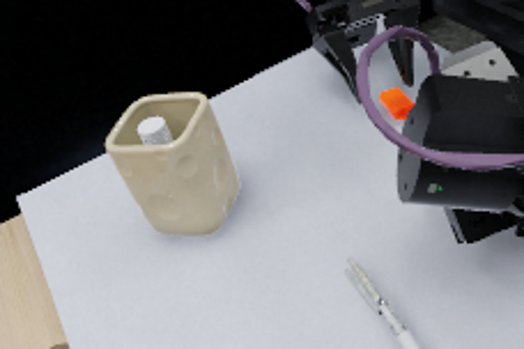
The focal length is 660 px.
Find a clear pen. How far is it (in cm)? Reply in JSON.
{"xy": [352, 274], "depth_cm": 53.4}
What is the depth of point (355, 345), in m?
0.494
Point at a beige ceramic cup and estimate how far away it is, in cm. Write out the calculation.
Position in the image: (194, 194)
Edge pixels: (143, 96), (211, 234)
Size in pixels = √((211 - 143)² + (234 - 96)²) = 154 px
Physical size ≈ 14.2 cm
Depth = focal length × physical size / size in pixels = 660 × 14.2 / 154 = 60.9 cm
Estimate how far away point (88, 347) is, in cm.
55.6
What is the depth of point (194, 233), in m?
0.613
